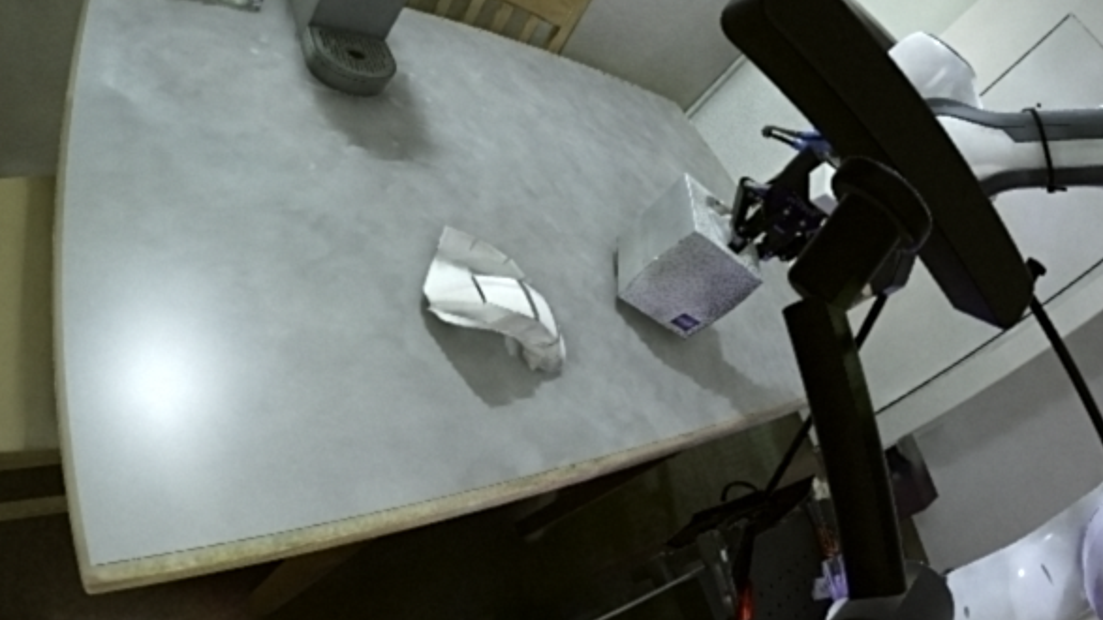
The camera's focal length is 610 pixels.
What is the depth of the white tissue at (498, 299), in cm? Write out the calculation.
Actual size ~ 14.2 cm
Opposite edges: (432, 263), (561, 335)
Apparent size = sqrt((561 - 432)**2 + (335 - 263)**2) = 148 px
Distance from the camera = focal length * actual size / apparent size = 610 * 14.2 / 148 = 58.5 cm
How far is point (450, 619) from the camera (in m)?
1.191
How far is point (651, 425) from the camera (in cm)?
61.9
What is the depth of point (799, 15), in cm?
14.6
